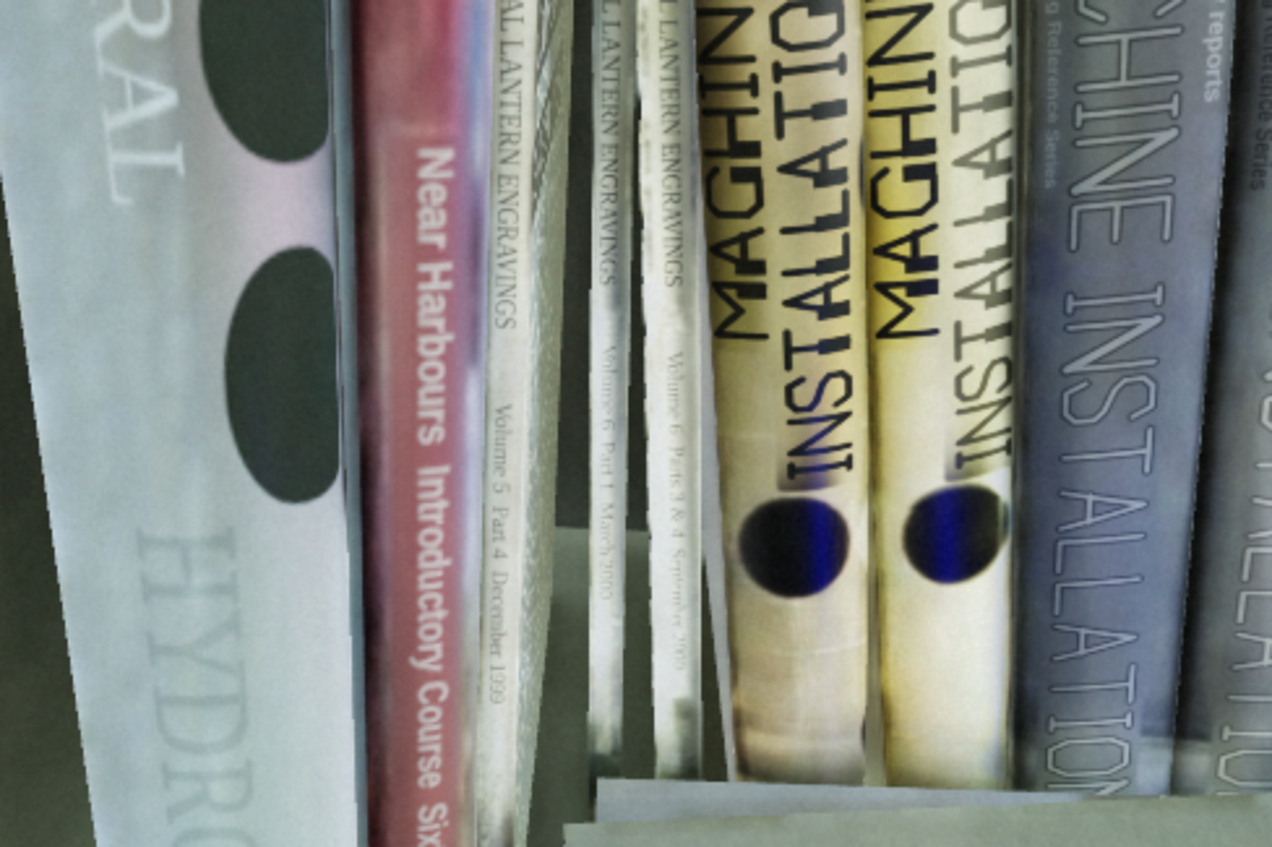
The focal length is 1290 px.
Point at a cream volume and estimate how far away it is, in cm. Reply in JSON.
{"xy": [957, 222], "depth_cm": 23.6}
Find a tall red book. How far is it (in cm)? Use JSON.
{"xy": [418, 43], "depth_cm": 16.4}
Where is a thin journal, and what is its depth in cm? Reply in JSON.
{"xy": [606, 168], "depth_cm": 23.2}
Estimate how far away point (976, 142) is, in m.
0.230
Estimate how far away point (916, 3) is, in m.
0.220
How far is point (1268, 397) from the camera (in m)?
0.248
